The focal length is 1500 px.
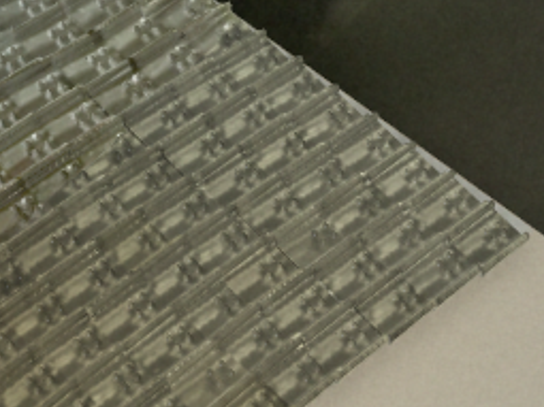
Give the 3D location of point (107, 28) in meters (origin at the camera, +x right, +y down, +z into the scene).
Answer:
(-0.044, -0.047, 0.403)

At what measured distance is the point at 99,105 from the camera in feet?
1.289

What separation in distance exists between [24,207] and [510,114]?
15.0cm

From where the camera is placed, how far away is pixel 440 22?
45.6 centimetres

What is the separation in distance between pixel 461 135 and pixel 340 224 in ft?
0.227

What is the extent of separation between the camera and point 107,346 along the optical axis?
0.356 m

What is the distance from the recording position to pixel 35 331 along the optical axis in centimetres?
35.6

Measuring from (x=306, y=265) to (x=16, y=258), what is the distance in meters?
0.071

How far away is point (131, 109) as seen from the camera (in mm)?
390

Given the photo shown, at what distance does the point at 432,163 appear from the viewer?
39.7 cm

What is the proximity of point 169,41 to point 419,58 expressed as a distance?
83mm

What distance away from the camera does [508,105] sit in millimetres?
442

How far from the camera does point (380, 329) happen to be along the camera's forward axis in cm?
36.7

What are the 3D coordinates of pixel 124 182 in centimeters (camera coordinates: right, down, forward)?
(-3.7, -0.5, 38.1)

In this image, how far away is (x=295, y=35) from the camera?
44.7cm

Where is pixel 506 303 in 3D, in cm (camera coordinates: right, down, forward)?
(5.9, 2.5, 37.7)
